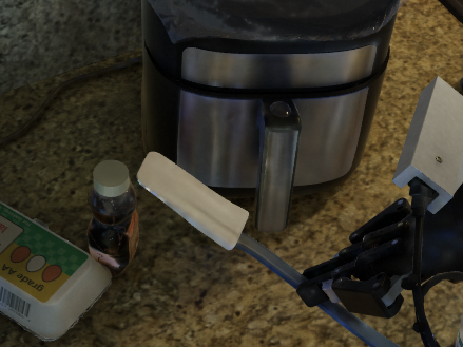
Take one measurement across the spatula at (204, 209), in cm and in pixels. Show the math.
Physical span ≈ 15.5 cm
Edges: (140, 166), (295, 269)
Span in pixels = √((295 - 140)² + (269 - 166)²) = 186 px
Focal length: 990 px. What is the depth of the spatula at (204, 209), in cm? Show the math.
Distance from the camera = focal length · physical span / span in pixels = 990 · 15.5 / 186 = 82.5 cm
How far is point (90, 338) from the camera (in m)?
1.029
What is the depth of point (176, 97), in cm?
101.5
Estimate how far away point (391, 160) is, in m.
1.229
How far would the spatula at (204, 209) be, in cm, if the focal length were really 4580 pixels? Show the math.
Distance from the camera = focal length · physical span / span in pixels = 4580 · 15.5 / 186 = 381.7 cm
